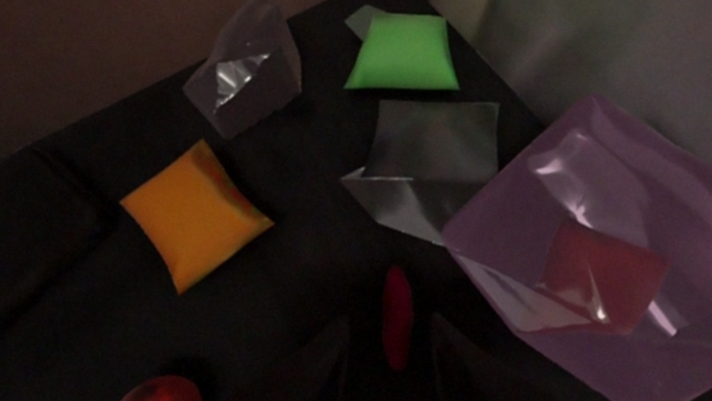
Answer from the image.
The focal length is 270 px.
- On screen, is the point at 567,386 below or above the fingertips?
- Below
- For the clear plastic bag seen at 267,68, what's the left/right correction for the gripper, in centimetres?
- Left: 6.7 cm
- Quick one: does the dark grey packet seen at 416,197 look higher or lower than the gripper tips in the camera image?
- Higher
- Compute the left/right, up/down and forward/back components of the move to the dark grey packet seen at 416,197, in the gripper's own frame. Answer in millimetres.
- Right: 15 mm, then up: 46 mm, then forward: 49 mm
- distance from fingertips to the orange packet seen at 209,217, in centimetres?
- 10.2 cm
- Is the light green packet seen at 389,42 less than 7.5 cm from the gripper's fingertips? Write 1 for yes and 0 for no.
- 0
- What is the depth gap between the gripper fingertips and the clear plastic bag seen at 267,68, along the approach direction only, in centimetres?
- 7.2 cm
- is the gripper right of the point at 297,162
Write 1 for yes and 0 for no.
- 1
